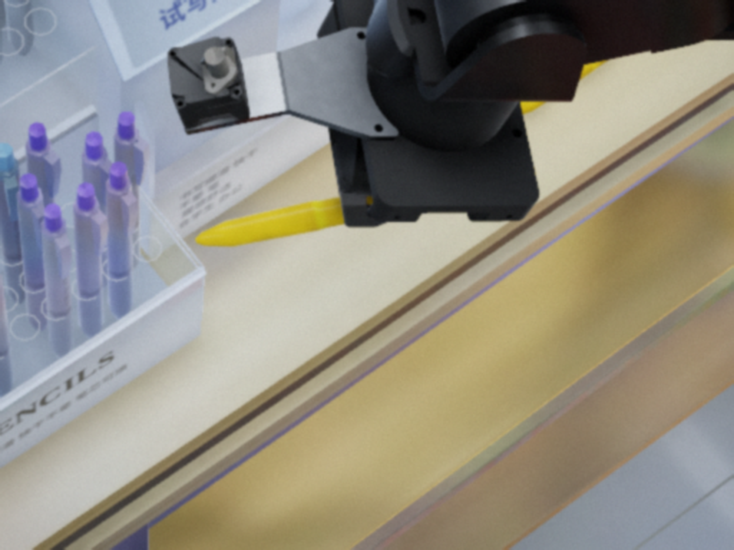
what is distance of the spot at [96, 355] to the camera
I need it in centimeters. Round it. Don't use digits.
one hundred thirteen centimetres
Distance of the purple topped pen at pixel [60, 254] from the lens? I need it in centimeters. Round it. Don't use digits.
one hundred five centimetres
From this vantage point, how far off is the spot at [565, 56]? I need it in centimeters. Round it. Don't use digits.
ninety-two centimetres
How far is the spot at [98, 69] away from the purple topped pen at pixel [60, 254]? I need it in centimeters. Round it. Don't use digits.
eight centimetres
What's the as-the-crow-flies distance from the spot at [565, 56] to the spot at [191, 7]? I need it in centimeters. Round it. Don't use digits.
twenty-one centimetres
